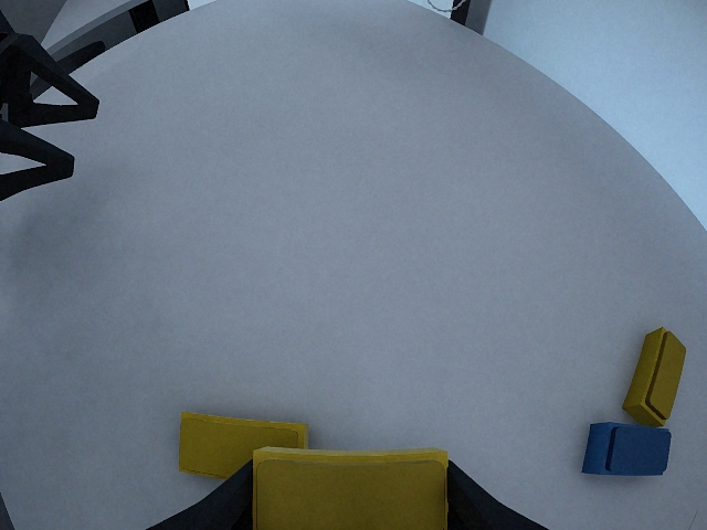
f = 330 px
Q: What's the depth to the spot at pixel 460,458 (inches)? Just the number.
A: 5.9
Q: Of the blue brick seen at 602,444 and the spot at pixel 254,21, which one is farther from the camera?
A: spot at pixel 254,21
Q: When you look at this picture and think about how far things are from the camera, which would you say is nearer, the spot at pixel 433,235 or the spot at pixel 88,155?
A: spot at pixel 433,235
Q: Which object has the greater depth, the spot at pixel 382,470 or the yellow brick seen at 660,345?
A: yellow brick seen at 660,345
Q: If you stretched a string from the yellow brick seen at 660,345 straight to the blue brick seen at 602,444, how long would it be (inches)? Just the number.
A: 3.4
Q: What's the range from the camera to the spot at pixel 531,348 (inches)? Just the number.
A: 6.9
